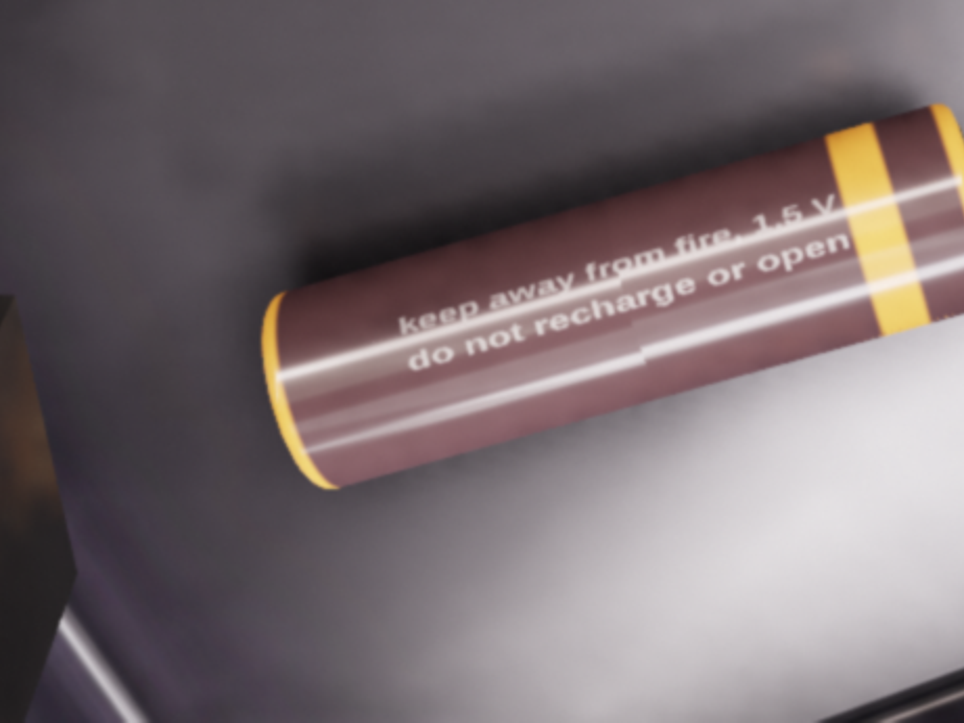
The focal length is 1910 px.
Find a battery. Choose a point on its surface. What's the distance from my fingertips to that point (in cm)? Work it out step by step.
Where the fingertips would meet: at (585, 375), depth ≈ 11.5 cm
Battery: at (797, 226), depth ≈ 12.4 cm
Ahead = object depth − fingertip depth = 12.4 − 11.5 = 0.9 cm
Right of the fingertips ≈ 1.3 cm
Down from the fingertips ≈ -0.9 cm
Straight-line distance = √(ahead² + right² + down²) = √(0.9² + 1.3² + (-0.9)²) = 1.8 cm
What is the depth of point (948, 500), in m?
0.147
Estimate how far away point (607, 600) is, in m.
0.150
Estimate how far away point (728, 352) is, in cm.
12.6
